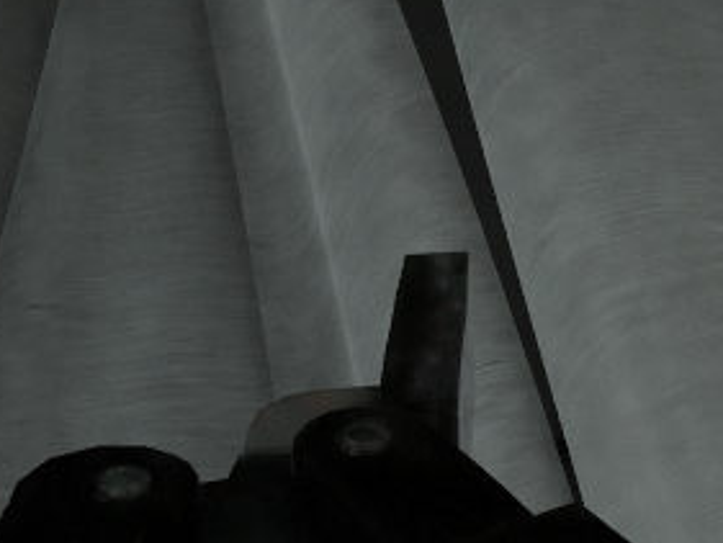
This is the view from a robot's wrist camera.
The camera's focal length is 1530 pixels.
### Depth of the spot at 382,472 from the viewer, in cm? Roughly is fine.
12 centimetres

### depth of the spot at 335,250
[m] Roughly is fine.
0.75 metres

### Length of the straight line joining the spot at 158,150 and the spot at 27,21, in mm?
417 millimetres

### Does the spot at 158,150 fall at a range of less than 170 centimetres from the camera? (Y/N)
Y

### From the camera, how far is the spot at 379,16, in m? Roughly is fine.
0.84 metres

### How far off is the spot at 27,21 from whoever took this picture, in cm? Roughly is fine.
139 centimetres

